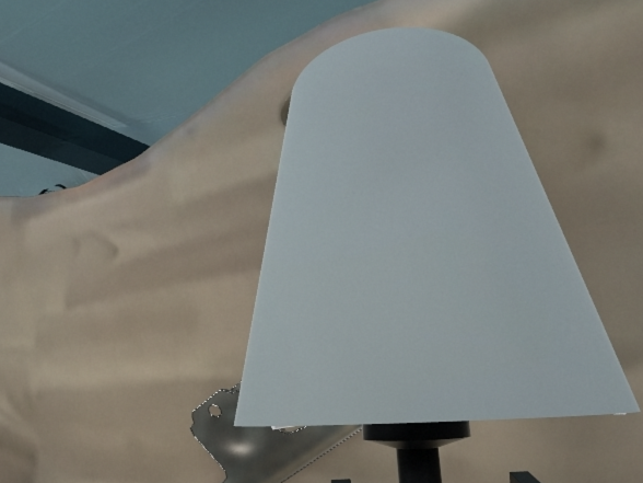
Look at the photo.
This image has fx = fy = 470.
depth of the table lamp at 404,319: 14.4 cm
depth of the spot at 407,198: 16.5 cm
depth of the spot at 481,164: 17.5 cm
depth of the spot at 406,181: 16.9 cm
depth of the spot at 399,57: 20.3 cm
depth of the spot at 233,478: 32.2 cm
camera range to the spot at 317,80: 21.9 cm
